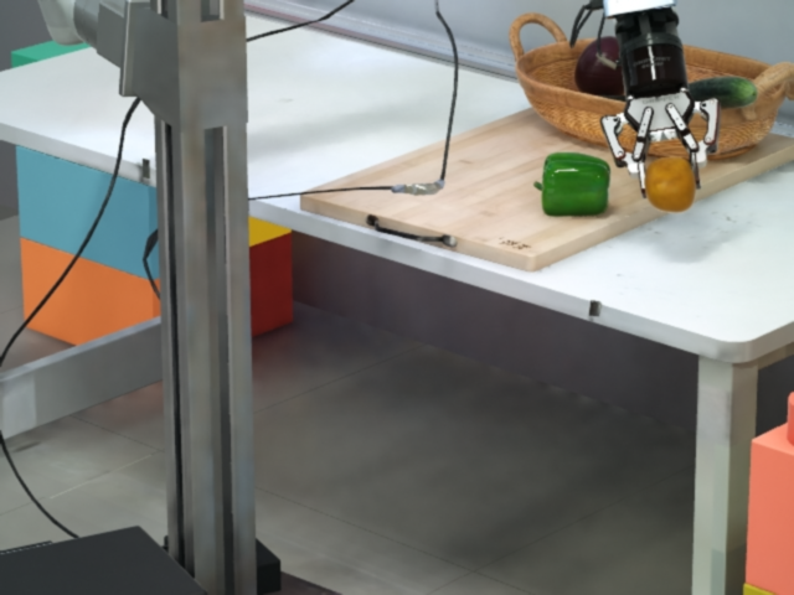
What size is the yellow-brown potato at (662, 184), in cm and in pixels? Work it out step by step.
True span: about 5.9 cm
Endpoints: (644, 184), (695, 184)
Span in the image = 695 - 644 = 51 px
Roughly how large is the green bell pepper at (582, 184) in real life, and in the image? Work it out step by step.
True span: about 9.4 cm
Endpoints: (533, 184), (610, 184)
Span in the image = 610 - 533 = 77 px
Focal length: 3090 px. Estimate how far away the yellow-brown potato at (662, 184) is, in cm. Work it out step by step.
Distance from the camera = focal length * true span / span in the image = 3090 * 5.9 / 51 = 357.5 cm
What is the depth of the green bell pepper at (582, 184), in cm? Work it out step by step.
Distance from the camera = focal length * true span / span in the image = 3090 * 9.4 / 77 = 377.2 cm
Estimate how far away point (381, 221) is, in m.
3.67
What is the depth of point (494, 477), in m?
4.35
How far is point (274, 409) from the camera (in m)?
4.59
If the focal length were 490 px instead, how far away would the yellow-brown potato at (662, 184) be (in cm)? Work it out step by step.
Distance from the camera = focal length * true span / span in the image = 490 * 5.9 / 51 = 56.7 cm
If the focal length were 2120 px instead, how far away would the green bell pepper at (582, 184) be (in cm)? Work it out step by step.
Distance from the camera = focal length * true span / span in the image = 2120 * 9.4 / 77 = 258.8 cm
